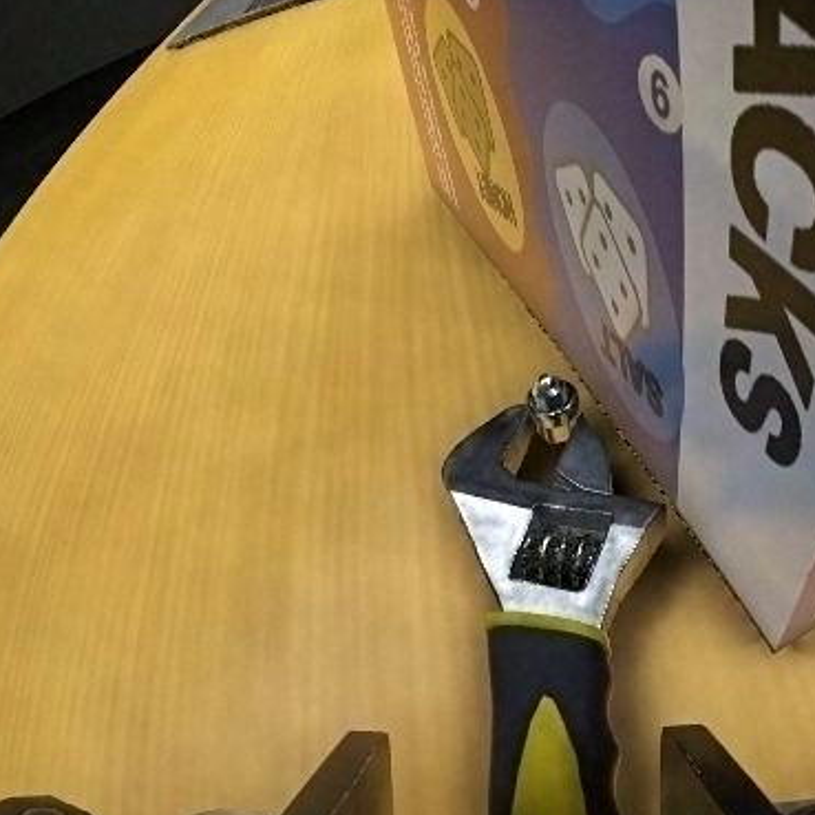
(1) To line the hand up with point (487, 102), how far left or right, and how far up or down? (Unit: cm) Positive means right and down.
Solution: -0.9, -14.9
(2) How far above or below the gripper's pointing line does point (60, 528) sit in the in-hand camera? (Unit: cm) Positive means down.
Solution: -3.4
(3) How far would the fingers have to move in a straight line to touch point (157, 734)? (Unit: cm)
Solution: 10.6
(4) Depth to point (487, 102), please. (Unit: cm)
Solution: 16.8
(5) How far forward, along the gripper's axis, is point (60, 528) from the tips of the jaws? (Unit: cm)
Solution: 9.8
(6) Could you work out how far sideways the hand must move to line up with point (60, 528)? (Unit: cm) Positive means right.
Solution: -15.4
